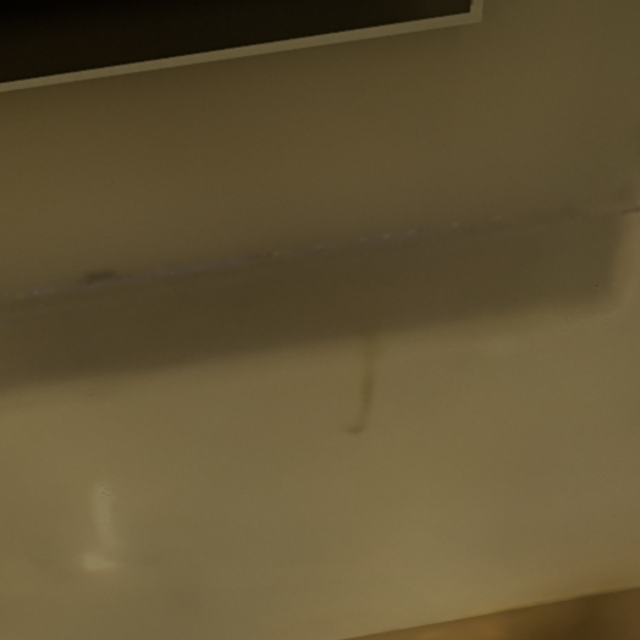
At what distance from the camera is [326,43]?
1.964 ft

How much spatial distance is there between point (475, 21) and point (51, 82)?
6.50 inches

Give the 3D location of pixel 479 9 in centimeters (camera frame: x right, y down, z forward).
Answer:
(6.1, -12.0, 60.7)

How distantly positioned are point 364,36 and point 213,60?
0.059 meters

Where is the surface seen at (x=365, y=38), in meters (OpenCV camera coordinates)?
(0.017, -0.108, 0.601)

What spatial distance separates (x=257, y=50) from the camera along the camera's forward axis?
1.955 ft

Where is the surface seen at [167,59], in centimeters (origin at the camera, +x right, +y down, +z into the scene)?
(-5.9, -10.0, 59.3)

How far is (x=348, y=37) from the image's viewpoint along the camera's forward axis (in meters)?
0.601

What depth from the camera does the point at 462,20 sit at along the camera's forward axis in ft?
1.995

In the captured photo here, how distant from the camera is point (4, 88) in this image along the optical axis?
22.89 inches

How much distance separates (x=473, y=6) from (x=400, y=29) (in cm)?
3.2

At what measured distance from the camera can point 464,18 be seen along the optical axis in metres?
0.609

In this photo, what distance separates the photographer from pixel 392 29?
60.4 cm

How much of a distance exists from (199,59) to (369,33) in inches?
2.62

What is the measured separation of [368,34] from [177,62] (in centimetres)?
7.4

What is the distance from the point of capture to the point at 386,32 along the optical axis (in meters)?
0.603

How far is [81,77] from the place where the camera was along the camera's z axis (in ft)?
1.921

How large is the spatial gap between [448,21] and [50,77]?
155 millimetres
